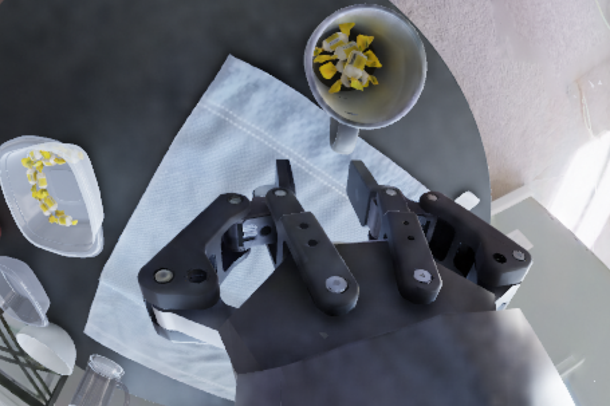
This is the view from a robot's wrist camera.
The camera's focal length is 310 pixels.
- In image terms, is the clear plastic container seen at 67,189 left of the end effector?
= yes
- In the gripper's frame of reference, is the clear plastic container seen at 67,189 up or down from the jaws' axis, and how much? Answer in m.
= 0.112 down
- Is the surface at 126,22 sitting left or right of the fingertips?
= left
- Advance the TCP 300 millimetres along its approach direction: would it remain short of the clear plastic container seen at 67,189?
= no
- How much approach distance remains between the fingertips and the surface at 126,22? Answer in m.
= 0.172
